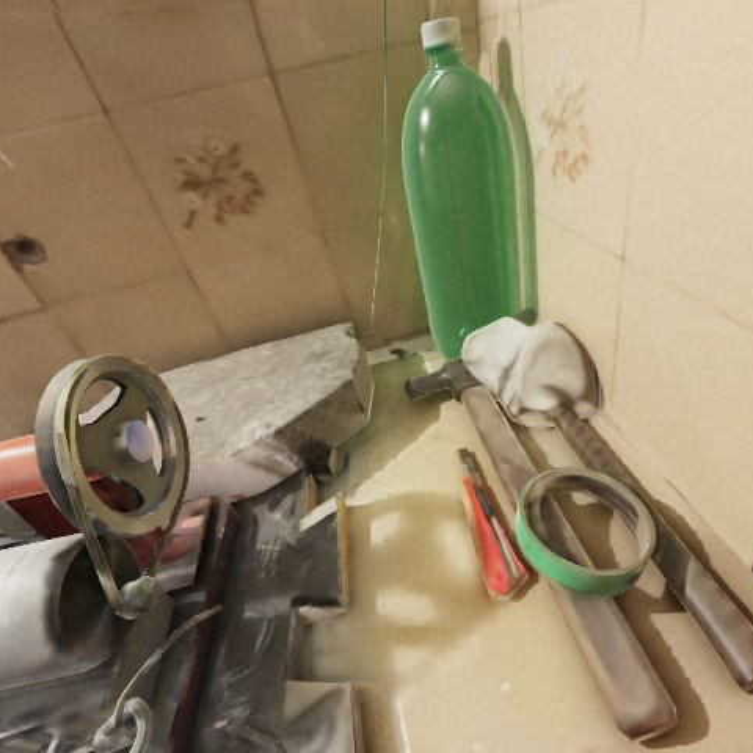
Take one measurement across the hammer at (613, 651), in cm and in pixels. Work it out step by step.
Physical size ≈ 3.2 cm
Edge pixels: (586, 665), (636, 640)
Size in pixels = √((636 − 586)² + (665 − 640)²) = 56 px
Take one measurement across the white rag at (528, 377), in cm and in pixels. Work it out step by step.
Physical size ≈ 10.0 cm
Edge pixels: (500, 403), (575, 336)
Size in pixels = √((575 − 500)² + (403 − 336)²) = 101 px
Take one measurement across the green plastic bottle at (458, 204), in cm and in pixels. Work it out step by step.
Physical size ≈ 10.4 cm
Edge pixels: (409, 213), (515, 195)
Size in pixels = √((515 − 409)² + (213 − 195)²) = 108 px
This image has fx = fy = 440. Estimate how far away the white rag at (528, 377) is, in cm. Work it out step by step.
Distance = focal length × physical size / size in pixels = 440 × 10.0 / 101 = 43.6 cm
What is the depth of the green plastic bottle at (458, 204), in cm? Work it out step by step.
Distance = focal length × physical size / size in pixels = 440 × 10.4 / 108 = 42.4 cm
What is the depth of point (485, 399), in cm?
43.8
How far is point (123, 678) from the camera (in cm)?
23.3
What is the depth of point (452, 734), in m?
0.244
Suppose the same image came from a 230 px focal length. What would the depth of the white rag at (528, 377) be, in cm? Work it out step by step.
Distance = focal length × physical size / size in pixels = 230 × 10.0 / 101 = 22.8 cm
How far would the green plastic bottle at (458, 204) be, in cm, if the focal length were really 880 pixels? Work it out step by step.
Distance = focal length × physical size / size in pixels = 880 × 10.4 / 108 = 84.7 cm
